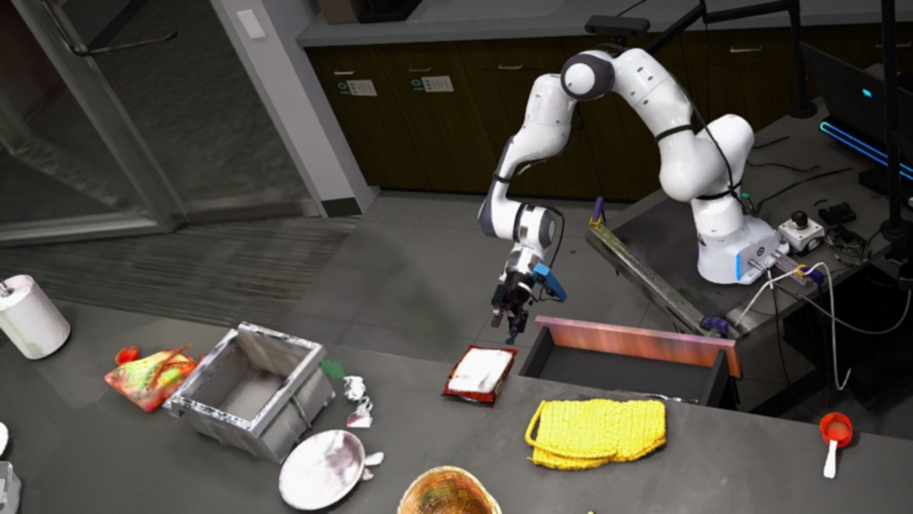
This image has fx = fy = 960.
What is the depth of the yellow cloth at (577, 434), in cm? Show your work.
True size ≈ 30.5 cm
Edge pixels: (525, 435), (665, 433)
Size in pixels = √((665 − 525)² + (435 − 433)²) = 140 px
Distance = focal length × true size / size in pixels = 960 × 30.5 / 140 = 209.1 cm
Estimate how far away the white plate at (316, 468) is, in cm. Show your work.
True size ≈ 21.2 cm
Edge pixels: (288, 504), (355, 436)
Size in pixels = √((355 − 288)² + (504 − 436)²) = 95 px
Distance = focal length × true size / size in pixels = 960 × 21.2 / 95 = 214.2 cm
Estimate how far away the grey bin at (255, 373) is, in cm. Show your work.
True size ≈ 31.4 cm
Edge pixels: (223, 443), (286, 334)
Size in pixels = √((286 − 223)² + (443 − 334)²) = 126 px
Distance = focal length × true size / size in pixels = 960 × 31.4 / 126 = 239.2 cm
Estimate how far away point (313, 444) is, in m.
2.26
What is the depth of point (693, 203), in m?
2.25
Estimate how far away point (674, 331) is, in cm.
343.6
